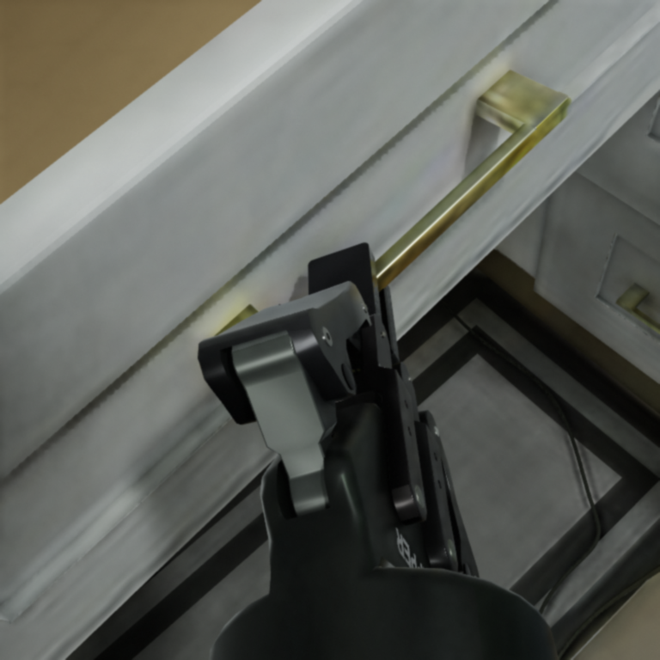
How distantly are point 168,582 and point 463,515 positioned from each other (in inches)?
15.50

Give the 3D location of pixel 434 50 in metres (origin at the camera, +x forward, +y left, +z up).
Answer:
(0.229, -0.031, 0.083)

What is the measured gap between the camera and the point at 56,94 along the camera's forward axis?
408 mm

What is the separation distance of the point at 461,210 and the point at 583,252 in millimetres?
614

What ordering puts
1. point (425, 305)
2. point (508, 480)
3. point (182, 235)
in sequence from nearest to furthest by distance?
point (182, 235) → point (425, 305) → point (508, 480)

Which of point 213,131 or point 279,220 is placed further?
point 279,220

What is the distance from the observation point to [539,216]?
2.842 ft

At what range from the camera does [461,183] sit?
0.860ft

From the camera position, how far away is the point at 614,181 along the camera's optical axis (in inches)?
27.58

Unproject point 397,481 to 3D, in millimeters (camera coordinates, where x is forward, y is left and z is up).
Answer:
(175, -15, -34)

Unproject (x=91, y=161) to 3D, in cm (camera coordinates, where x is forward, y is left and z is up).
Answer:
(18.0, 5.5, 3.9)

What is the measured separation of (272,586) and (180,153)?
0.325ft

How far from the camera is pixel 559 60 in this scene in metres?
0.308

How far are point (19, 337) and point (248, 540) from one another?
88.1 centimetres

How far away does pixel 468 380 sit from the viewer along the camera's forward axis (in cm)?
107.4

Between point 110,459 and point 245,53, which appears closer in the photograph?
point 245,53

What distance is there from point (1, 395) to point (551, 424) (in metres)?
0.927

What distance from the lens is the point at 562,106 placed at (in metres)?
0.270

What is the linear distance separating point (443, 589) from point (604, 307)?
79.1 cm

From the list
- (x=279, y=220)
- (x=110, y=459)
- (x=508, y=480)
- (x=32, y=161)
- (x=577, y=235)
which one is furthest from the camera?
(x=508, y=480)

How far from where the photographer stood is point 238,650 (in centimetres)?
14.8

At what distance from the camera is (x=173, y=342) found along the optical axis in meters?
0.240

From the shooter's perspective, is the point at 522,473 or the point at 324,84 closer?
the point at 324,84
